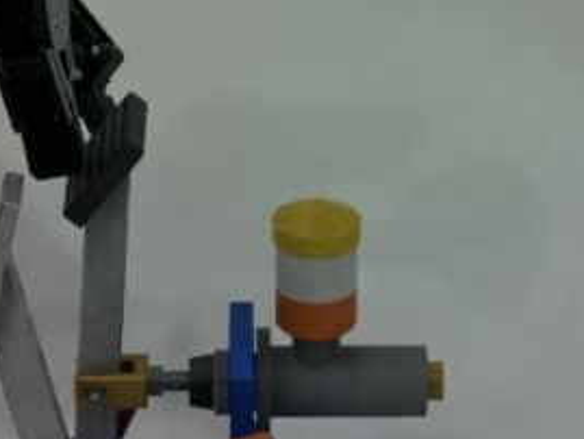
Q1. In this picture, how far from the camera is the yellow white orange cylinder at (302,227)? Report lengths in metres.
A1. 1.19 metres

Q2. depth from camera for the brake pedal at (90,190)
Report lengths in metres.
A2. 1.17 metres

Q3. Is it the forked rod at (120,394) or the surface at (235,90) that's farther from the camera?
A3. The surface at (235,90)

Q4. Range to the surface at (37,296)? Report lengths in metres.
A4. 1.45 metres

